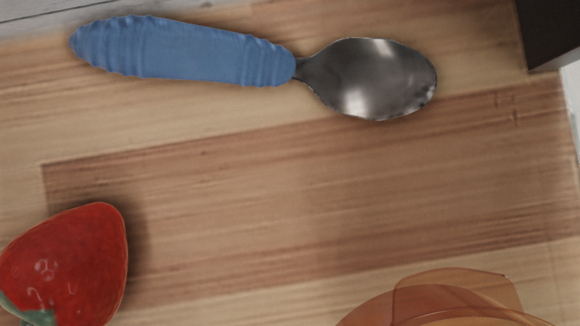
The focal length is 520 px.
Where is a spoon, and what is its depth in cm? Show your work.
Location: (353, 73)
Endpoints: (70, 48), (436, 85)
Apparent size = √((436 − 70)² + (85 − 48)²) = 368 px
Physical size ≈ 13.5 cm
Distance = focal length × physical size ÷ apparent size = 520 × 13.5 ÷ 368 = 19.1 cm
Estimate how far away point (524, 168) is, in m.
0.199
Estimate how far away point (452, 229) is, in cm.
19.8
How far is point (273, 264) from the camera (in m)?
0.198
